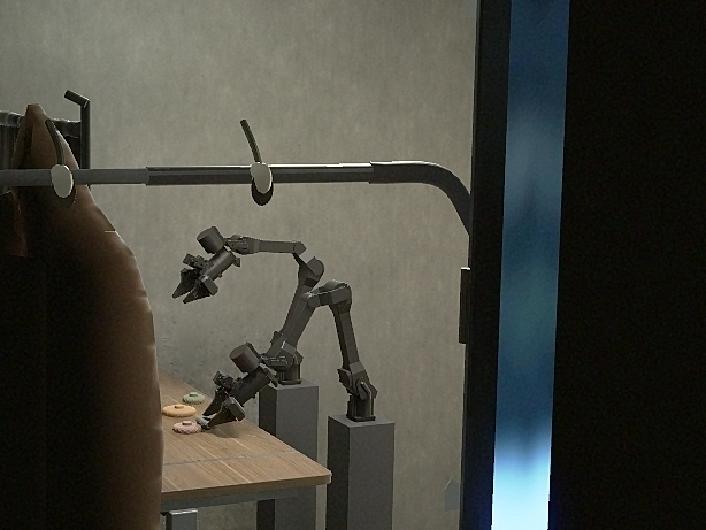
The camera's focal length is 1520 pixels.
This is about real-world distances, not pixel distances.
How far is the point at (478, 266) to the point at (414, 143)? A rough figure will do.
3.0 meters.
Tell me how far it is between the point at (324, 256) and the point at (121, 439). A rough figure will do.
3.0 meters.
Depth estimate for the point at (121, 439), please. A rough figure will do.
2.3 meters.
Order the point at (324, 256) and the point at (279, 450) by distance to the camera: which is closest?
The point at (279, 450).
